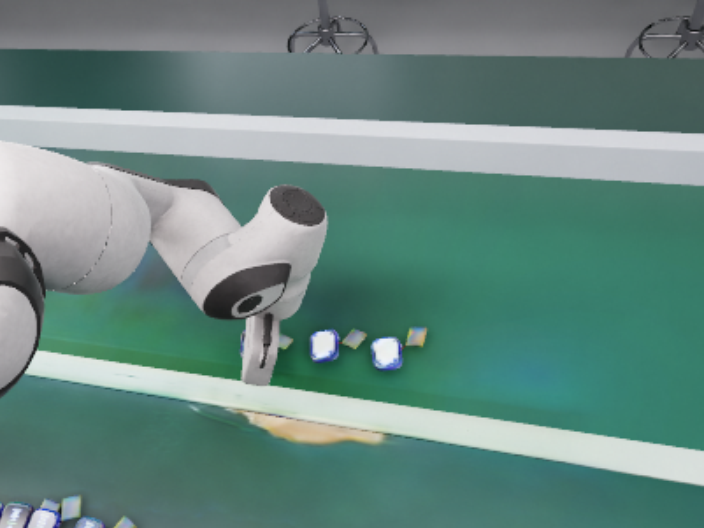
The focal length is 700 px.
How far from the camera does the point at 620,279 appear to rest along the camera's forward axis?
1065 mm

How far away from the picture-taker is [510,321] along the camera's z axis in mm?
1034

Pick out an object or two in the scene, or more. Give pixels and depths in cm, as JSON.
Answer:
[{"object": "side rail", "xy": [548, 449], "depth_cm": 90.5}]

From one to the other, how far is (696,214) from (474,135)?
1.172 feet

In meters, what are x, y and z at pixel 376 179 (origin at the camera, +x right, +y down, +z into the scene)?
(0.042, -0.149, 1.246)

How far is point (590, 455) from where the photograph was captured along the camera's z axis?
89.6 cm

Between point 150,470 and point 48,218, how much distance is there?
0.546 m

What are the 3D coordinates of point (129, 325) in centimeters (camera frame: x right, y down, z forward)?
(-35.5, 9.8, 109.0)

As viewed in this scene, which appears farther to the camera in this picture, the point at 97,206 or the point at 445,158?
the point at 445,158

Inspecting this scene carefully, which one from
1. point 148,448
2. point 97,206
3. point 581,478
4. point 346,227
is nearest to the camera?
point 97,206

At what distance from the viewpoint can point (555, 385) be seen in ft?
3.166

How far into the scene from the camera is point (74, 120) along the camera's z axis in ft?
4.356

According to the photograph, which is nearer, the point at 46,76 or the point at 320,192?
the point at 320,192

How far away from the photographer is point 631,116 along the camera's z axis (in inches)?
50.59

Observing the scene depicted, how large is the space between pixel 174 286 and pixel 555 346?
0.592m

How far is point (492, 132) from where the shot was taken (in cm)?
118.7

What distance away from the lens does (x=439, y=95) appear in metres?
1.376

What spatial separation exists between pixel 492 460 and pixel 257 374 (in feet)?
1.039
